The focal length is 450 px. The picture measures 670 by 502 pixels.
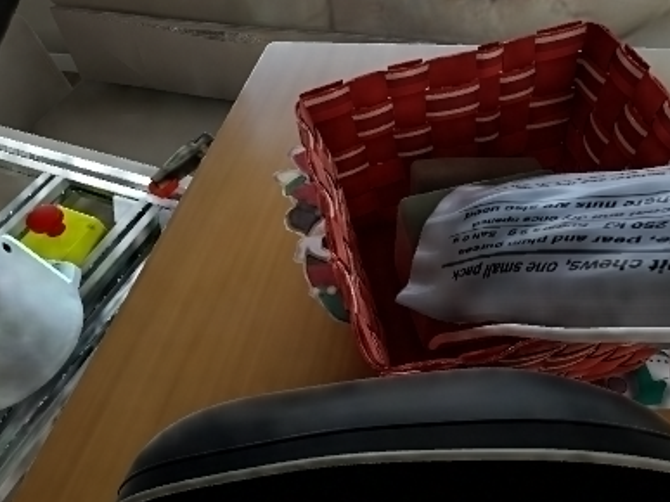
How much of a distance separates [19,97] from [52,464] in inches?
62.69

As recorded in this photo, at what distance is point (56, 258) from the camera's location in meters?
0.53

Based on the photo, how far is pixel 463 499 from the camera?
0.13 m

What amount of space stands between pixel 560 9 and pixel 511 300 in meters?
1.15

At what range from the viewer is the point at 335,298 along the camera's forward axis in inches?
8.95

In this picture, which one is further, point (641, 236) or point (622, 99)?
point (622, 99)

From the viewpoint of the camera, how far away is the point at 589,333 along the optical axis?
0.09 metres

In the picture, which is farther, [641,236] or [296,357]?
[296,357]

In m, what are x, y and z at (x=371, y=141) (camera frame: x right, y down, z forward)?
(0.018, -0.049, 0.211)

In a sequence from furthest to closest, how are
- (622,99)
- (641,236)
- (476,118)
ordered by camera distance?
(476,118)
(622,99)
(641,236)

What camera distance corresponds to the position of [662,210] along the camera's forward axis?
11.9 centimetres

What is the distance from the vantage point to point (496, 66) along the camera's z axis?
0.640 feet

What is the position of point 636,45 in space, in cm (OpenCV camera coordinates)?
(64.6, -43.3, 94.8)

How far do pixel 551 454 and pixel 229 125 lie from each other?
0.997 ft

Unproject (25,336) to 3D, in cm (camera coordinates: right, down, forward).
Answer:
(-26.6, 7.7, 40.5)

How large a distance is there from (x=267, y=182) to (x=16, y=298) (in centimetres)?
26.8

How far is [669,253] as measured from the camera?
4.15 inches

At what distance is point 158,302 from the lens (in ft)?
0.80

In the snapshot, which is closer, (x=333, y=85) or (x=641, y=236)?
(x=641, y=236)

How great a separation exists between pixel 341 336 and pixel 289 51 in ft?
0.87

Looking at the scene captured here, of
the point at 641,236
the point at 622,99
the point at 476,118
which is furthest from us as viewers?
the point at 476,118

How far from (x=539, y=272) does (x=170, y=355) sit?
0.17 meters

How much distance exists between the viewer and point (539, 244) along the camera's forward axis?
0.13m
